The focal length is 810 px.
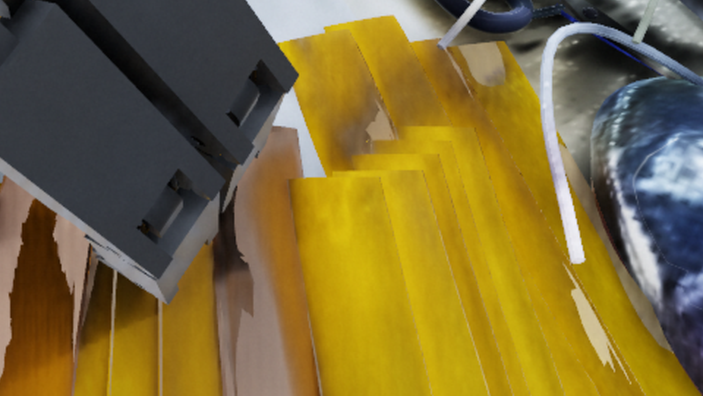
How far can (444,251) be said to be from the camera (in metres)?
0.264

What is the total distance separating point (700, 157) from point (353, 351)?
140 mm

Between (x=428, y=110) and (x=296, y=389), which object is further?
(x=428, y=110)

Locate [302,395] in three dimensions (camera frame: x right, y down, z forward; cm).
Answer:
(-1.4, 5.5, 22.4)

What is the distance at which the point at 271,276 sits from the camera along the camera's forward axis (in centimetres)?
24.0

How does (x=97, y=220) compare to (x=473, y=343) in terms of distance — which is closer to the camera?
(x=97, y=220)

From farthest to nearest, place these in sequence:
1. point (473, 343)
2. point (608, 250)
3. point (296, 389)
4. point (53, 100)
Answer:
point (608, 250)
point (473, 343)
point (296, 389)
point (53, 100)

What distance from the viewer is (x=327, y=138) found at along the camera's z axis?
0.293m

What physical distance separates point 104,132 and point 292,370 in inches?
4.27

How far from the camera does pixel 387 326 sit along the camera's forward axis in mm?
240

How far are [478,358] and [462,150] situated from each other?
0.284 feet

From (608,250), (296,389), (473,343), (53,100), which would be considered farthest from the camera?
(608,250)

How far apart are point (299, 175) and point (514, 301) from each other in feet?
0.267

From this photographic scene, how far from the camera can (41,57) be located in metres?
0.127

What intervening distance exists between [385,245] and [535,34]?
0.163 m

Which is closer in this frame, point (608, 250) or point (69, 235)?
point (69, 235)

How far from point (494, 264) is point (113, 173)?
0.160m

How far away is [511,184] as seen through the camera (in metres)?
0.300

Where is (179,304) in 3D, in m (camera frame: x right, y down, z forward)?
(-0.049, 0.030, 0.228)

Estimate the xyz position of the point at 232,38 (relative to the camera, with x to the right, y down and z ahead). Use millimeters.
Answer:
(-24, -32, 161)

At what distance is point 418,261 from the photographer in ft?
0.849

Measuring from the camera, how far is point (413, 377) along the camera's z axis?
232mm

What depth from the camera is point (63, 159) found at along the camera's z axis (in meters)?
0.136
